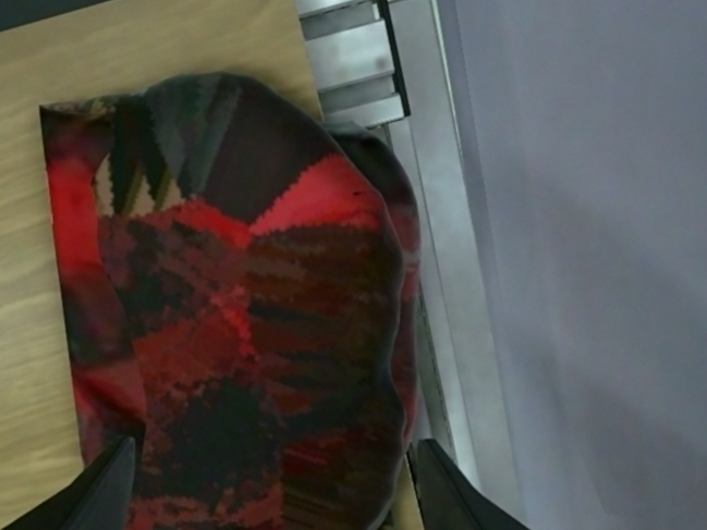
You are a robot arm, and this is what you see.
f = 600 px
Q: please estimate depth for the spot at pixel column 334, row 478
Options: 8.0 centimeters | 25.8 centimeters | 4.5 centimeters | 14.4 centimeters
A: 25.8 centimeters
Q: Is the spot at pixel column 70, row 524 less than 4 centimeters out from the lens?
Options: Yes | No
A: No
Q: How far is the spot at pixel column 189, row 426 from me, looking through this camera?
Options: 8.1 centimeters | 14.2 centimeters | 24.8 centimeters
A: 24.8 centimeters
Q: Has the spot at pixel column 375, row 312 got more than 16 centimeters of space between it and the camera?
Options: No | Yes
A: Yes
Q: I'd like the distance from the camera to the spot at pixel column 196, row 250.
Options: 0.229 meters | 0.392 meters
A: 0.229 meters
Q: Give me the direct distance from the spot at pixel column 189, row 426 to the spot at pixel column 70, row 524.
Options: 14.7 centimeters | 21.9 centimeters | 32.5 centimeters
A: 14.7 centimeters
